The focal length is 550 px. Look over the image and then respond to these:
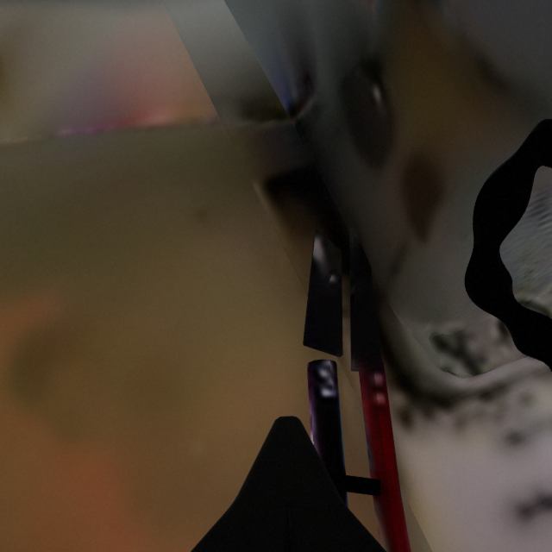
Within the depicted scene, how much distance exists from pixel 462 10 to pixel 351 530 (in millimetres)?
80

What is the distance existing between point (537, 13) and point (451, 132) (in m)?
0.033

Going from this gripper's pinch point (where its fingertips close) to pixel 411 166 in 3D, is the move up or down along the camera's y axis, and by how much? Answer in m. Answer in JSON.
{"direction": "up", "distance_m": 0.059}

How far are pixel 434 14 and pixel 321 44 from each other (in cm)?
6.3

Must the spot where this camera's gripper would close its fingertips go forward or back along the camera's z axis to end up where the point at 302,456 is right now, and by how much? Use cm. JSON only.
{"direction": "back", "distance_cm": 2.3}

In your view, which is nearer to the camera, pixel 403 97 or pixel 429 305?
pixel 403 97

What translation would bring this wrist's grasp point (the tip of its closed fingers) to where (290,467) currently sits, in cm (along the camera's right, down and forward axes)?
(0.0, -0.4, -2.7)

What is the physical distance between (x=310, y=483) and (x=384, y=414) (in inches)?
2.78

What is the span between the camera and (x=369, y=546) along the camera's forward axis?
6.6 cm

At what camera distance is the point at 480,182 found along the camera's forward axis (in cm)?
10.9

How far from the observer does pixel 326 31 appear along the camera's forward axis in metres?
0.149

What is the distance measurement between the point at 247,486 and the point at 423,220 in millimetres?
81

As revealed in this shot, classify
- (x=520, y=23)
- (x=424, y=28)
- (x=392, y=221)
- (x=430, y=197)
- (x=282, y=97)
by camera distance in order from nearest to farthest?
(x=520, y=23) < (x=424, y=28) < (x=430, y=197) < (x=392, y=221) < (x=282, y=97)

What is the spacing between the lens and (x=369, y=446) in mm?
146

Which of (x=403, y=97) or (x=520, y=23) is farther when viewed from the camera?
(x=403, y=97)

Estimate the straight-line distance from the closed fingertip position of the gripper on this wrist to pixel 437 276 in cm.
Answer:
5.9

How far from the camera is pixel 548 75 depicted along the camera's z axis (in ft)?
0.275

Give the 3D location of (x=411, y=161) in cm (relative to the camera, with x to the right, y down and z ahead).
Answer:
(3.2, -2.7, 12.9)

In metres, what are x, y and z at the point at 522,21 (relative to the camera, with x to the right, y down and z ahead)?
(0.036, -0.037, 0.080)

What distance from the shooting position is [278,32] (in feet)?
0.616

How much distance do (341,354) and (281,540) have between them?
0.093m

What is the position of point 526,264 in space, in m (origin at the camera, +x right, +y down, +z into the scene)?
(0.066, -0.003, 0.144)

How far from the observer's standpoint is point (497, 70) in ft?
0.295

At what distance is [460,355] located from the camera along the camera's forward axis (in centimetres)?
16.1

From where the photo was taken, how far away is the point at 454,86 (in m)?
0.103

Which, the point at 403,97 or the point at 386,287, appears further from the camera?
the point at 386,287

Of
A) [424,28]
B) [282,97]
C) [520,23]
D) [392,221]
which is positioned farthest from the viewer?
[282,97]
